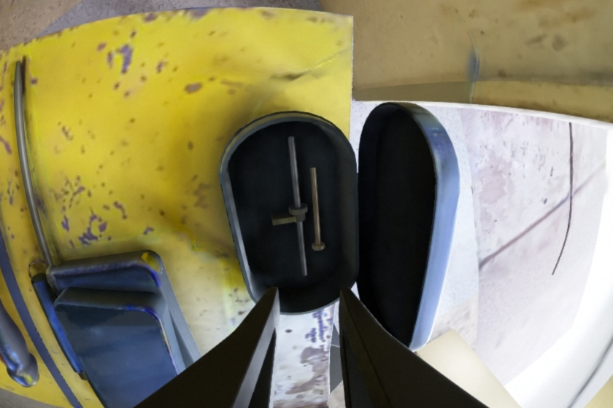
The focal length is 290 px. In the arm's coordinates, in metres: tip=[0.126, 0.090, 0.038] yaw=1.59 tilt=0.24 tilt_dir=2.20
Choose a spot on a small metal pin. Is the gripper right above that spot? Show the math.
Small metal pin: pixel (280, 218)
Going straight down, the gripper lands at: (287, 234)
Offset right in the image ≈ -0.005 m
Offset up in the image ≈ 0.012 m
Image right, in the arm's axes = (cos(yaw), sin(yaw)) = (cos(1.59), sin(1.59)) = (-0.019, 1.000)
Image up, in the arm's axes = (-sin(yaw), cos(yaw)) = (-1.000, -0.019)
Move = offset right × image right + offset up × image up = -0.005 × (-0.019, 1.000) + 0.012 × (-1.000, -0.019) = (-0.012, -0.005) m
New position = tip + move = (0.126, 0.090) + (-0.012, -0.005) = (0.114, 0.085) m
Length of the move = √((-0.012)² + (-0.005)²) = 0.013 m
Lined up (within 0.02 m)? 0.013 < 0.02, so yes
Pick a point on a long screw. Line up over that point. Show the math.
Long screw: pixel (318, 247)
Going straight down, the gripper lands at: (287, 234)
Offset right in the image ≈ 0.016 m
Offset up in the image ≈ -0.006 m
Image right, in the arm's axes = (cos(yaw), sin(yaw)) = (cos(1.59), sin(1.59)) = (-0.019, 1.000)
Image up, in the arm's axes = (-sin(yaw), cos(yaw)) = (-1.000, -0.019)
Move = offset right × image right + offset up × image up = 0.016 × (-0.019, 1.000) + (-0.006) × (-1.000, -0.019) = (0.006, 0.016) m
New position = tip + move = (0.126, 0.090) + (0.006, 0.016) = (0.132, 0.106) m
Length of the move = √(0.006² + 0.016²) = 0.017 m
Lined up to begin with (within 0.02 m)? 0.017 < 0.02, so yes
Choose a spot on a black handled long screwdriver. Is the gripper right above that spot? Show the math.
Black handled long screwdriver: pixel (17, 76)
Going straight down, the gripper lands at: (287, 234)
Offset right in the image ≈ -0.154 m
Offset up in the image ≈ 0.104 m
Image right, in the arm's axes = (cos(yaw), sin(yaw)) = (cos(1.59), sin(1.59)) = (-0.019, 1.000)
Image up, in the arm's axes = (-sin(yaw), cos(yaw)) = (-1.000, -0.019)
Move = offset right × image right + offset up × image up = -0.154 × (-0.019, 1.000) + 0.104 × (-1.000, -0.019) = (-0.101, -0.156) m
New position = tip + move = (0.126, 0.090) + (-0.101, -0.156) = (0.025, -0.066) m
Length of the move = √((-0.101)² + (-0.156)²) = 0.186 m
Lined up (within 0.02 m)? 0.186 ≥ 0.02, so no
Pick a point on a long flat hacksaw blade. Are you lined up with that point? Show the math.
Long flat hacksaw blade: pixel (30, 326)
Going straight down, the gripper lands at: (287, 234)
Offset right in the image ≈ -0.214 m
Offset up in the image ≈ -0.073 m
Image right, in the arm's axes = (cos(yaw), sin(yaw)) = (cos(1.59), sin(1.59)) = (-0.019, 1.000)
Image up, in the arm's axes = (-sin(yaw), cos(yaw)) = (-1.000, -0.019)
Move = offset right × image right + offset up × image up = -0.214 × (-0.019, 1.000) + (-0.073) × (-1.000, -0.019) = (0.077, -0.213) m
New position = tip + move = (0.126, 0.090) + (0.077, -0.213) = (0.203, -0.123) m
Length of the move = √(0.077² + (-0.213)²) = 0.226 m
Lined up (within 0.02 m)? 0.226 ≥ 0.02, so no
